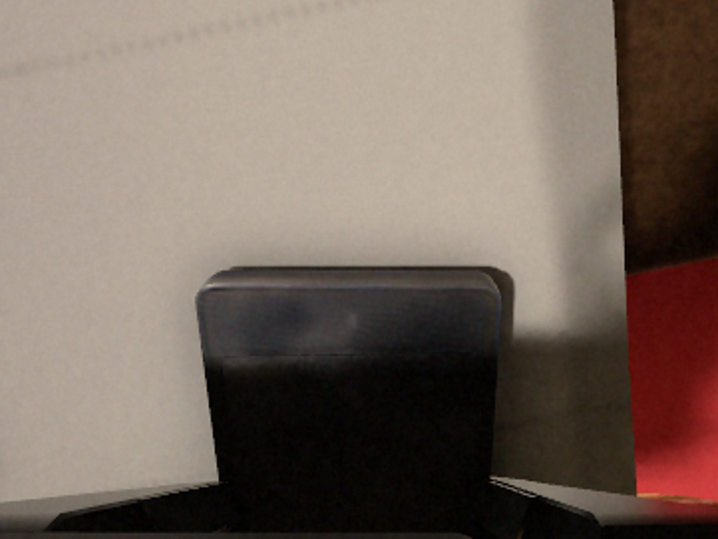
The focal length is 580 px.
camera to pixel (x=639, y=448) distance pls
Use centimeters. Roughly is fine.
Roughly 38 centimeters

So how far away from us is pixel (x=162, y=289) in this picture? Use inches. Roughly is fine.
Roughly 5 inches

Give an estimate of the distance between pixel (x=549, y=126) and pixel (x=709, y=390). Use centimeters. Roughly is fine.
Roughly 33 centimeters

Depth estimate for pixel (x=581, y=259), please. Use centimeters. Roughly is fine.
Roughly 12 centimeters

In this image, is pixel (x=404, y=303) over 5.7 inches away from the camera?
No

